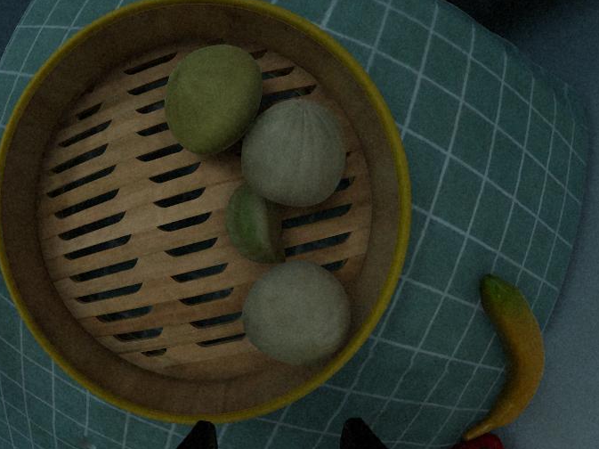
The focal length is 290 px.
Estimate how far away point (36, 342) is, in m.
0.183
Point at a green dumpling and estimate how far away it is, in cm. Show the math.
Location: (251, 212)
Opposite edges: (226, 226), (281, 220)
Apparent size = sqrt((281 - 226)^2 + (226 - 220)^2) = 55 px
Physical size: about 2.8 cm
Depth = focal length * physical size / apparent size = 290 * 2.8 / 55 = 14.8 cm
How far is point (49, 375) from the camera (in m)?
0.188
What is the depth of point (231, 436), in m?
0.197
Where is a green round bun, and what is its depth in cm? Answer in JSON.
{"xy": [227, 99], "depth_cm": 10.4}
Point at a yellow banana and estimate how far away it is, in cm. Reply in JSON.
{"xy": [511, 310], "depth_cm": 16.6}
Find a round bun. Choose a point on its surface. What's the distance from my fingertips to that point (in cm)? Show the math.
Where the fingertips would meet: at (281, 444), depth: about 8.7 cm
Round bun: at (311, 313), depth: about 11.9 cm
Ahead = object depth - fingertip depth = 11.9 - 8.7 = 3.2 cm
Right of the fingertips: about 1.2 cm
Down from the fingertips: about -4.2 cm
Distance = sqrt(ahead^2 + right^2 + down^2) = sqrt(3.2^2 + 1.2^2 + (-4.2)^2) = 5.4 cm
